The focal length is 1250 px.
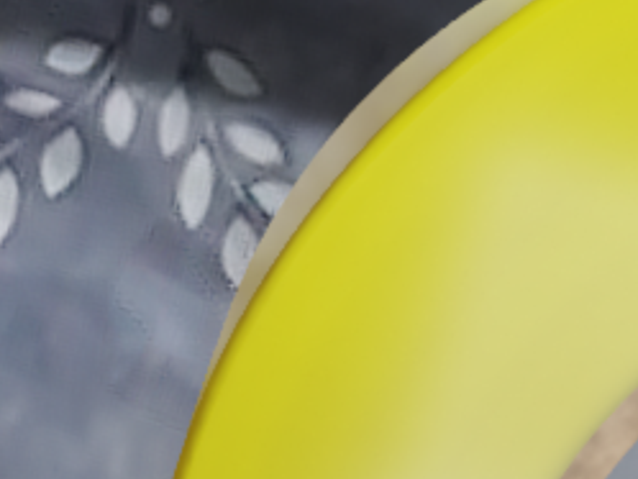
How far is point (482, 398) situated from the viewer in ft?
0.319

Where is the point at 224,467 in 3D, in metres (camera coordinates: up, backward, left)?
(-0.018, -0.098, 0.007)

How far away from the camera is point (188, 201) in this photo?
20.8 centimetres

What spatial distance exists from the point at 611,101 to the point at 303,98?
0.376 ft

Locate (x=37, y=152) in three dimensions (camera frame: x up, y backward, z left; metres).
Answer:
(0.014, -0.208, 0.047)

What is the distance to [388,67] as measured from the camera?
20.4 centimetres

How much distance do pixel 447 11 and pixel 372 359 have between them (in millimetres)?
117

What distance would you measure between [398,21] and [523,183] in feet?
0.370

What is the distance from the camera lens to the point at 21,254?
211 millimetres

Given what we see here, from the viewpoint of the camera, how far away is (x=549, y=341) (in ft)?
0.316

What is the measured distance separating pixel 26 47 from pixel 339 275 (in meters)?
0.125

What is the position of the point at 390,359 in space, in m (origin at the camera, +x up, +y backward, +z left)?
(-0.009, -0.097, -0.006)

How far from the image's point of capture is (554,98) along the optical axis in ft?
0.307

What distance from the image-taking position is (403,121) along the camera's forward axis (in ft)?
0.308

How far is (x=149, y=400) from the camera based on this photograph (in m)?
0.214

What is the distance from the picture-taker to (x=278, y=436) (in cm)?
9.8
